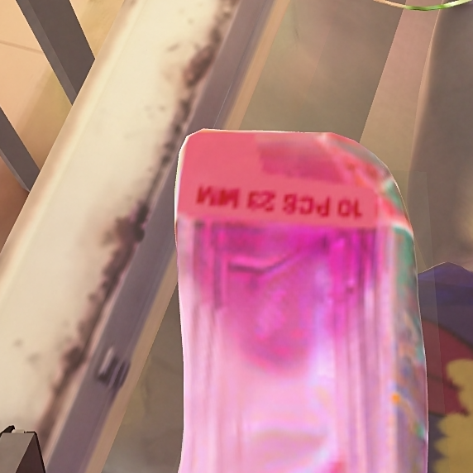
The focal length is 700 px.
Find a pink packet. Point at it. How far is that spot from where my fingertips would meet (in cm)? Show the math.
Where the fingertips would meet: at (277, 428), depth ≈ 15.4 cm
Pink packet: at (282, 404), depth ≈ 16.3 cm
Forward = object depth - fingertip depth = 16.3 - 15.4 = 0.9 cm
Right of the fingertips ≈ 0.1 cm
Down from the fingertips ≈ -0.3 cm
Distance = √(forward² + right² + down²) = √(0.9² + 0.1² + (-0.3)²) = 1.0 cm
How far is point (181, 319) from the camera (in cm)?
17.4
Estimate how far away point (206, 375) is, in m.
0.166
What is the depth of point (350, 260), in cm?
17.4
